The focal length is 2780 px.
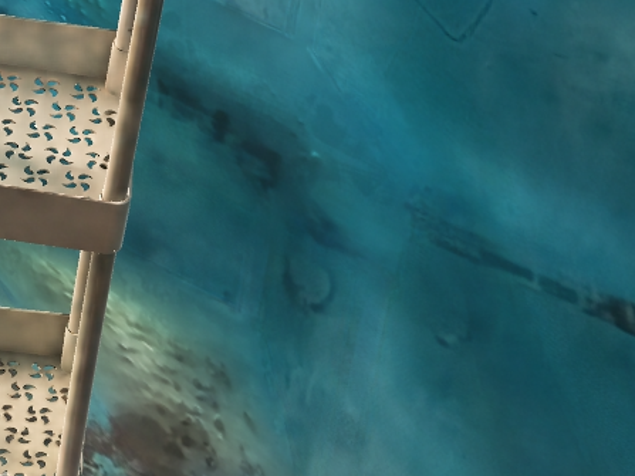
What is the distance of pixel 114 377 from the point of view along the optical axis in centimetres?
227.4

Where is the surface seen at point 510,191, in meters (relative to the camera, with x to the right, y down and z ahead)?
(0.134, -0.033, 1.933)

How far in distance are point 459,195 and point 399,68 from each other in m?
0.105

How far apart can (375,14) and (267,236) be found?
24.9 centimetres

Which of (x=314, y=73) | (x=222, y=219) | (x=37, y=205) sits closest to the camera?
(x=37, y=205)

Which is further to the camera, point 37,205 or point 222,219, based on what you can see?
point 222,219

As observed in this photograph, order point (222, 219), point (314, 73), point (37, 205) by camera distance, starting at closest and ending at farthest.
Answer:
point (37, 205) → point (314, 73) → point (222, 219)

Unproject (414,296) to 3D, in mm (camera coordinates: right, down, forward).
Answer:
(71, 43, 2042)

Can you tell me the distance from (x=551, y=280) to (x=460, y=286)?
0.079 meters

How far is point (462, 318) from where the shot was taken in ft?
6.662

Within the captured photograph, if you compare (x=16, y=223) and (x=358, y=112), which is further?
(x=358, y=112)

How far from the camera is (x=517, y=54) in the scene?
6.102 ft

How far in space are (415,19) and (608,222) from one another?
0.192 metres

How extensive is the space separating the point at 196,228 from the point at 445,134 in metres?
0.268

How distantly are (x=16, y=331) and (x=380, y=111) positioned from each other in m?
0.352

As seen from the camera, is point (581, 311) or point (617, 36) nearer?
point (617, 36)

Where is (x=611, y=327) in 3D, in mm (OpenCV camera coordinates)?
(207, 63, 1960)

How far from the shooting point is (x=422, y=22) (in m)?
1.886

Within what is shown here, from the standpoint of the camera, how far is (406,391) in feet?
6.912

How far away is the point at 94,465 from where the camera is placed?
2.354 m

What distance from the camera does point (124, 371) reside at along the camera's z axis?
2264 mm

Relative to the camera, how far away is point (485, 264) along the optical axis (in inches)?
78.23

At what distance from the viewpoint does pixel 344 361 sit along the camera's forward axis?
2123 mm
